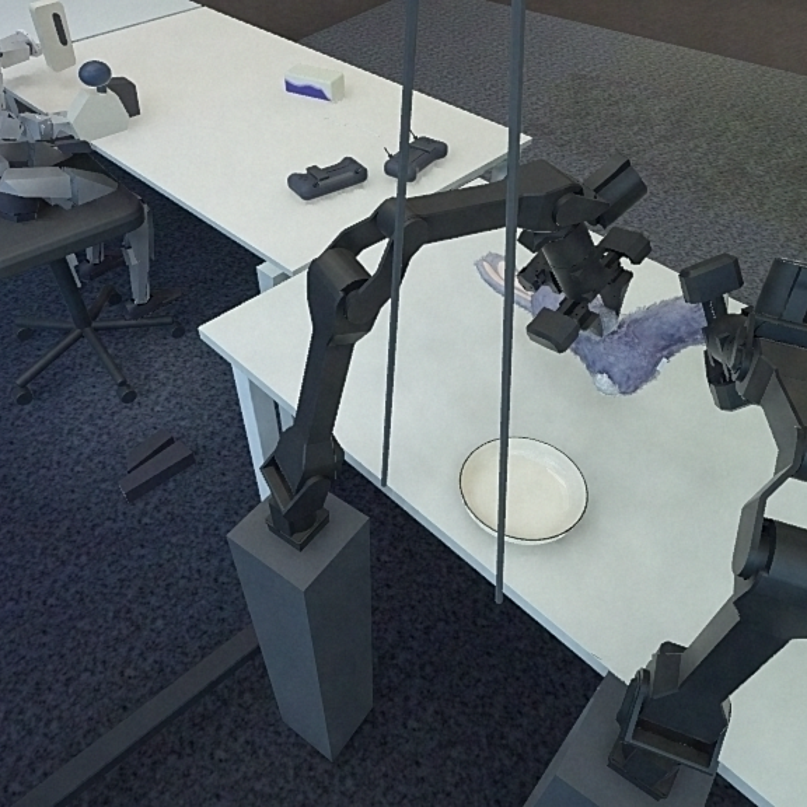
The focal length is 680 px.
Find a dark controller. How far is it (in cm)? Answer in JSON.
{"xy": [346, 170], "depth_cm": 152.7}
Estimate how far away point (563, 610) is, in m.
0.858
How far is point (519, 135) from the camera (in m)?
0.325
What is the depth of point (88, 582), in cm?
169.2
